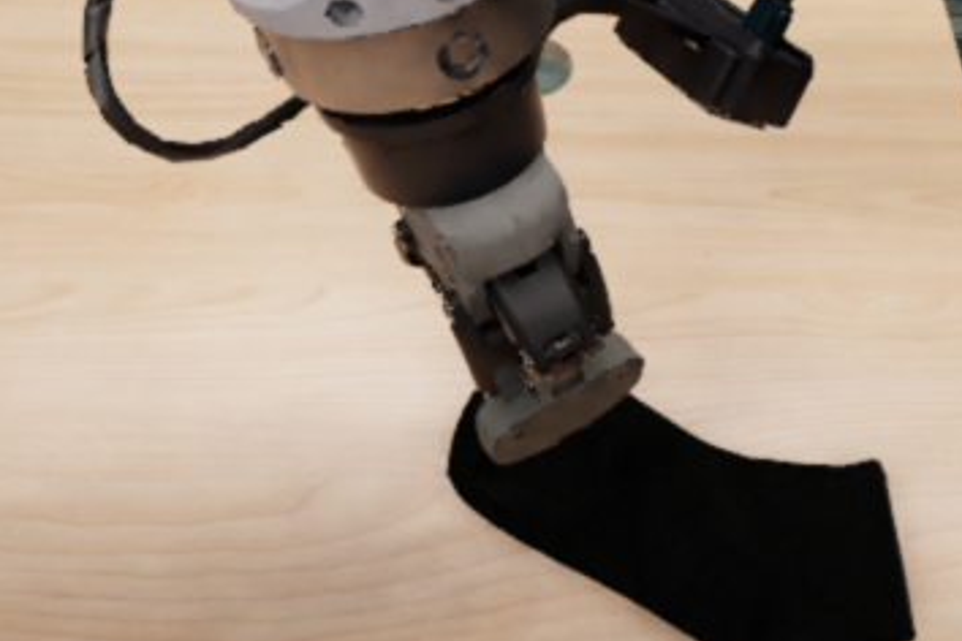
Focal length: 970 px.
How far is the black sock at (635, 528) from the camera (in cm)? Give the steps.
Actual span ≈ 18.9 cm
Edge pixels: (448, 478), (910, 603)
Span in the image = √((910 − 448)² + (603 − 478)²) = 479 px
Distance from the camera = focal length × actual span / span in the image = 970 × 18.9 / 479 = 38.3 cm
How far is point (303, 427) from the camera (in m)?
0.419
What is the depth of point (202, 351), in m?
0.438
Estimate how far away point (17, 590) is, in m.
0.377
